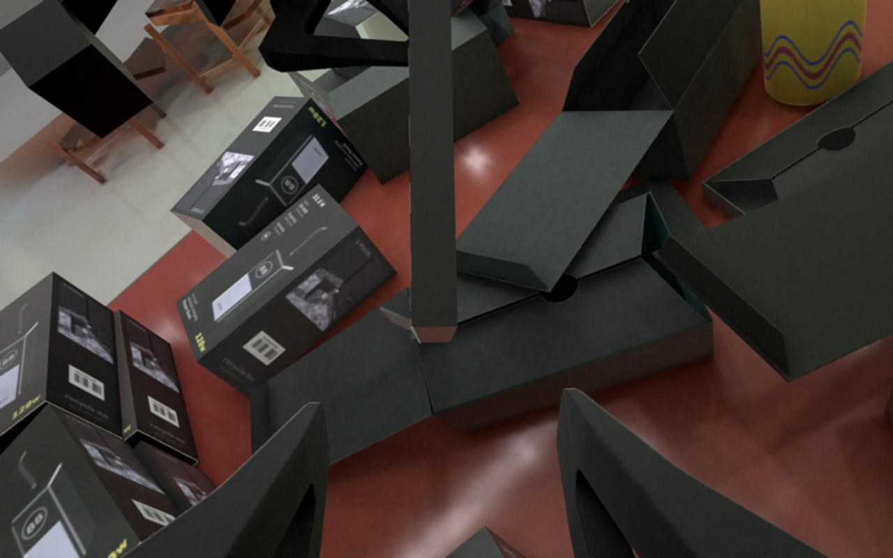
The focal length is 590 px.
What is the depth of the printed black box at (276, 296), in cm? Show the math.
Physical span ≈ 17.8 cm
Opposite edges: (197, 362), (360, 227)
Apparent span = √((360 - 197)² + (362 - 227)²) = 212 px
Depth = focal length · physical span / apparent span = 590 · 17.8 / 212 = 49.5 cm
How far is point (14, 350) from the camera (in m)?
0.49
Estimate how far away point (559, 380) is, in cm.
36.2
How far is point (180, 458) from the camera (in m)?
0.51
